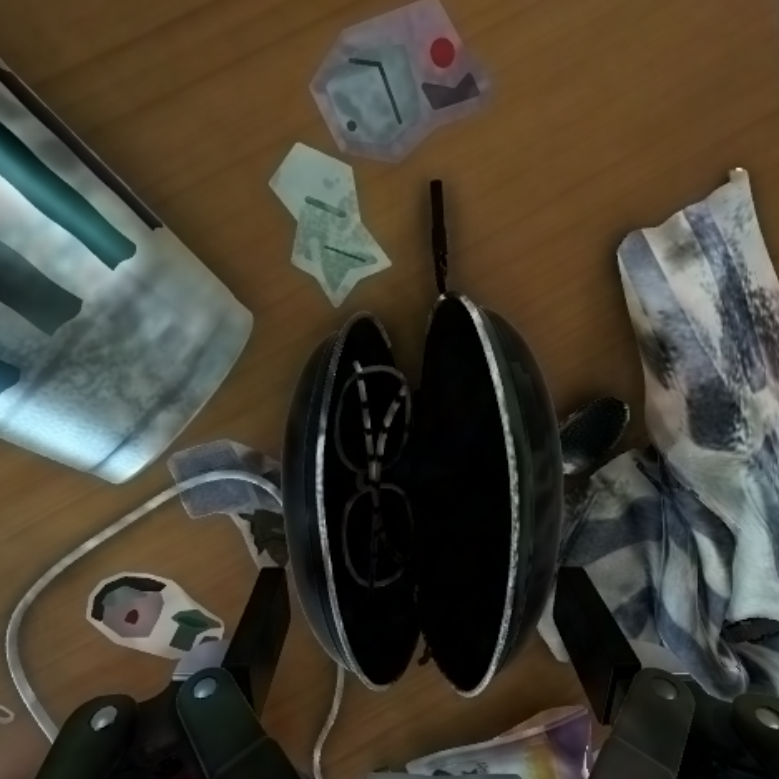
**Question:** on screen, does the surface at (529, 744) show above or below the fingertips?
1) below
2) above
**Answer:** 1

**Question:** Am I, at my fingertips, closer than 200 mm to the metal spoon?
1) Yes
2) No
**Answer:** 1

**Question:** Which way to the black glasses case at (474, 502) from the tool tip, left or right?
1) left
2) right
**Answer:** 2

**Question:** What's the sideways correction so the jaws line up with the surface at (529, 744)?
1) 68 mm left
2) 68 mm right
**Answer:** 2

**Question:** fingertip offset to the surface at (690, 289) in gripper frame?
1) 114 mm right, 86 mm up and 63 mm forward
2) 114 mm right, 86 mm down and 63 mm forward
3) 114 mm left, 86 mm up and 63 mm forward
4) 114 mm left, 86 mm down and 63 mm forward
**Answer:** 1

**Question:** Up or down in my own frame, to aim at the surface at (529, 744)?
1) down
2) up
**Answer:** 1

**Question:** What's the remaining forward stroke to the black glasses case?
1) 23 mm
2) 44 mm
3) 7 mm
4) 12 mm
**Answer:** 2

